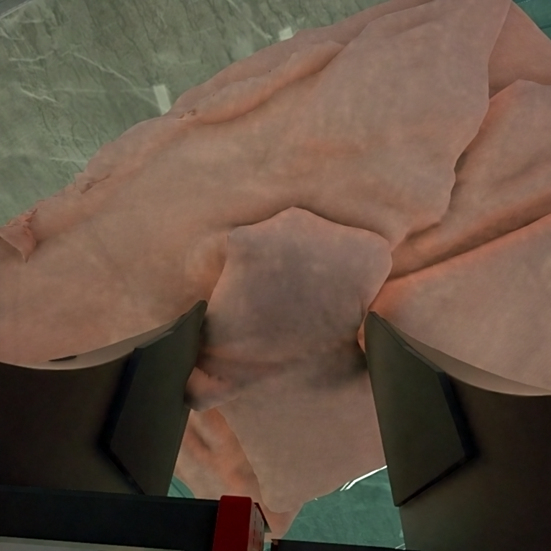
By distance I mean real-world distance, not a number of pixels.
The segment joining pixel <283, 388> and pixel <140, 39> has a length of twenty-six centimetres.
The range from the camera to pixel <283, 388> is thirteen centimetres.
The actual distance between pixel <505, 322> and pixel <300, 286> is close to nine centimetres.
Looking through the camera, pixel <186, 396> is about twelve centimetres away.
Comparing how far pixel <140, 39> and pixel <505, 322> are from the camera, the farther is pixel <140, 39>.
Pixel <300, 286> sits deeper in the scene than pixel <62, 417>, by six centimetres.
Pixel <214, 463> lies at roughly seventeen centimetres from the camera.
From pixel <186, 396> to pixel <62, 417> it is six centimetres.
